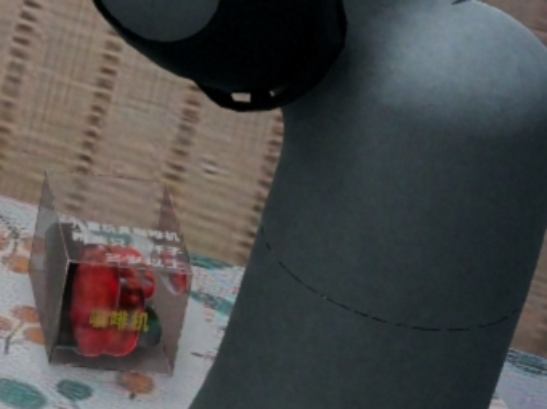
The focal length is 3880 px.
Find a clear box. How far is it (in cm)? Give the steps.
Pixel: (137, 283)
Endpoints: (99, 370), (121, 176)
Size in the image = sqrt((121 - 99)^2 + (370 - 176)^2) = 195 px
Physical size ≈ 13.1 cm
Depth = focal length * physical size / size in the image = 3880 * 13.1 / 195 = 260.7 cm
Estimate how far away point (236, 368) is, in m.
1.549
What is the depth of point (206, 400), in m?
1.572
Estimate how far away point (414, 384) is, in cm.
151.3
